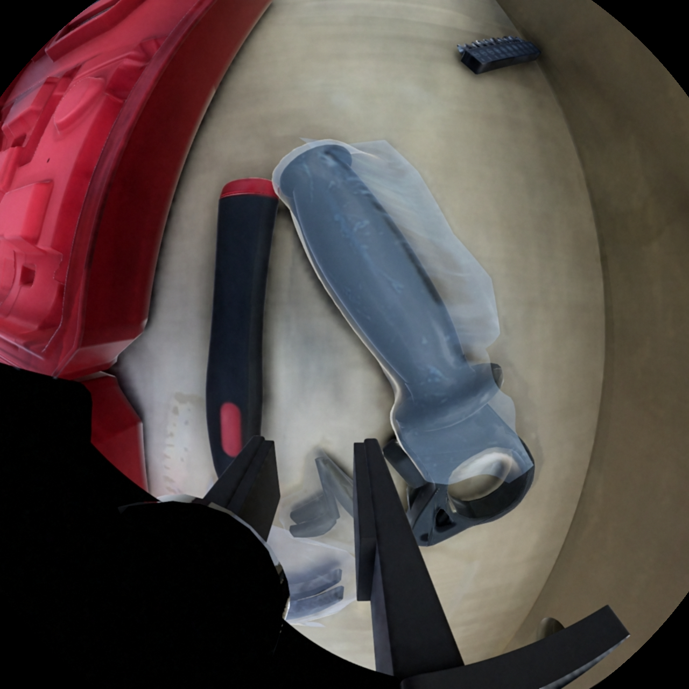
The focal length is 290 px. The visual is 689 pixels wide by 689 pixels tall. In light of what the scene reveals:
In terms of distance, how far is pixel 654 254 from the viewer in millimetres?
75

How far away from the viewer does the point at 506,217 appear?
0.371ft

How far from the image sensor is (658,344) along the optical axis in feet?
0.259

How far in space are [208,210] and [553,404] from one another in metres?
0.192

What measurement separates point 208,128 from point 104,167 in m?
0.067

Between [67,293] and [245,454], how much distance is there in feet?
0.272

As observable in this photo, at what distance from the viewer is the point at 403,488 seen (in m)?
0.124

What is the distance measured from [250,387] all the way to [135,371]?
0.070 meters

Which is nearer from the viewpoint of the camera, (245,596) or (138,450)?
(245,596)

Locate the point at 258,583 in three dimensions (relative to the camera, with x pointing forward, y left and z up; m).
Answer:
(0.013, 0.005, -0.014)

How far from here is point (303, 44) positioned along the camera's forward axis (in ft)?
0.338

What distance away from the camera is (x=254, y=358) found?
10.4 centimetres

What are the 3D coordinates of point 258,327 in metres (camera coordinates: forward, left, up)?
(0.105, 0.032, 0.006)

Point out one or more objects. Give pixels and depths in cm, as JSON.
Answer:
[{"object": "side handle", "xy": [374, 239], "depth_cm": 8.5}, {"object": "black screwdriver bit strip", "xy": [498, 58], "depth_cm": 9.3}]

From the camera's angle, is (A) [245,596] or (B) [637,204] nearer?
(A) [245,596]

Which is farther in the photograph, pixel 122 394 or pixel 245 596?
pixel 122 394

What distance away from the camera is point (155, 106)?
0.228 feet

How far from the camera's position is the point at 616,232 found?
0.098m
